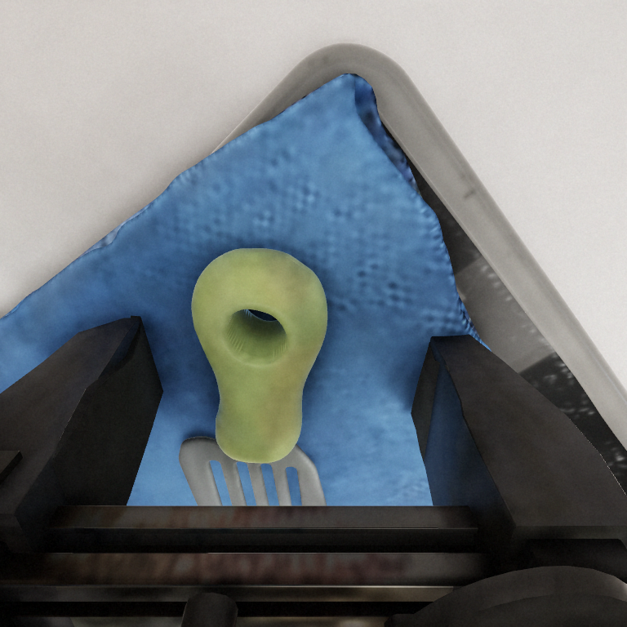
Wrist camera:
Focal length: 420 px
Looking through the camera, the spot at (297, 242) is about 7.8 cm away.
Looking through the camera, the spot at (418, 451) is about 10.2 cm away.
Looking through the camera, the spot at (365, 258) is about 7.7 cm away.
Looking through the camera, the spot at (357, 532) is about 5.3 cm away.
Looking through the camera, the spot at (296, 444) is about 9.7 cm away.
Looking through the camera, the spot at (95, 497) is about 6.3 cm away.
